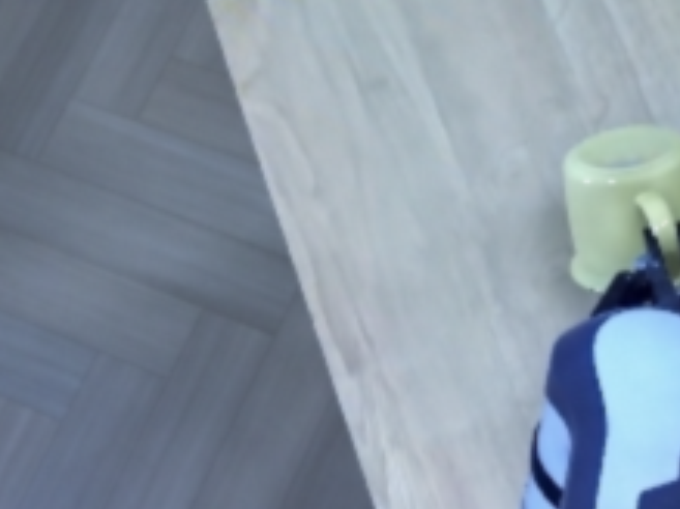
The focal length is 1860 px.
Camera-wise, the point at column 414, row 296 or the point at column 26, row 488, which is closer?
point at column 414, row 296
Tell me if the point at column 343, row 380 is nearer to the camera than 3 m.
Yep
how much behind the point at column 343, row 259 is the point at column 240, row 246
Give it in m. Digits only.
0.78
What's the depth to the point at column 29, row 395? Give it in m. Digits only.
2.11
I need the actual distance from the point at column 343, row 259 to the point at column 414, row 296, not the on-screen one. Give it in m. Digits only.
0.06
